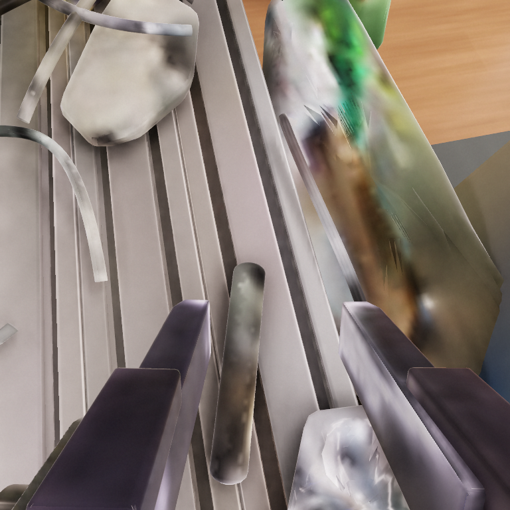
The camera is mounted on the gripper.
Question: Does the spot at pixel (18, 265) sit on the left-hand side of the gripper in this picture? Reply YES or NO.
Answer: YES

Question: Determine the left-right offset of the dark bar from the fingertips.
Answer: That's 1.3 centimeters to the left.

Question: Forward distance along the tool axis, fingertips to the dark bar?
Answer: Around 4.3 centimeters to go.

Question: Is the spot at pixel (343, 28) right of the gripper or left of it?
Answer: For the spot at pixel (343, 28), it's right.

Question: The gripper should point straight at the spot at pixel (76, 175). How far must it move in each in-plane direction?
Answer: It needs 9.6 centimeters to the left and 3.9 centimeters up.

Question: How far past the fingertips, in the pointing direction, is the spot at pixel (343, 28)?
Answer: Roughly 32.4 centimeters ahead of the tips.

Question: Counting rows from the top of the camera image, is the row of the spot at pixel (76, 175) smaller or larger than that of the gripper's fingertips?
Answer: The row number is smaller for the spot at pixel (76, 175).

